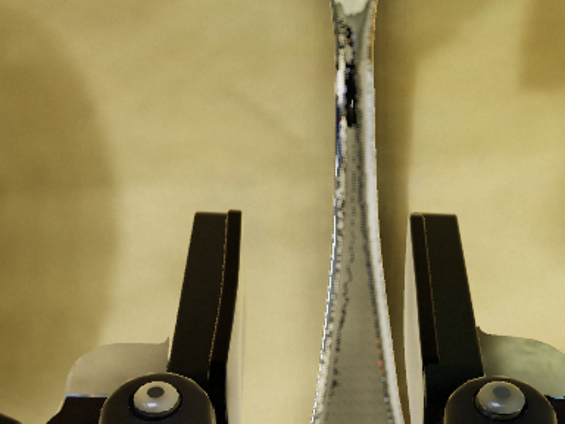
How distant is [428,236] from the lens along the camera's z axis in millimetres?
161

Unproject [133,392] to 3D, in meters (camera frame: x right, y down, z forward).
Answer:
(-0.016, 0.019, 0.131)

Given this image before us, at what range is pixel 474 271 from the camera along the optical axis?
21.9 centimetres

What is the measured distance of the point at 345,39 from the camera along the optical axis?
0.185 meters

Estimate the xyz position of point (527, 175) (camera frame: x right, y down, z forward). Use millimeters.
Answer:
(43, -6, 211)

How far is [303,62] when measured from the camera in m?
0.205

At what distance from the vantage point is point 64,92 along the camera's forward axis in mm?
208

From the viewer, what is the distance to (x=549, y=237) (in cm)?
21.6

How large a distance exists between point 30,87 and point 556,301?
102mm

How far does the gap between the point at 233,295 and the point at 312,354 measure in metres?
0.080

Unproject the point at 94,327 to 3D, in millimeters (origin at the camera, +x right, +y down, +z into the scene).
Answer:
(-35, 21, 227)

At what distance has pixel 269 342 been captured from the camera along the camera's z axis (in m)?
0.227

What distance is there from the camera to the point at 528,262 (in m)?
0.218

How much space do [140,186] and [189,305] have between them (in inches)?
2.72

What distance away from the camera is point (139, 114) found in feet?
0.687

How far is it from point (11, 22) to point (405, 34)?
0.067 metres

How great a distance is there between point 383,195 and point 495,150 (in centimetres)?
2.1
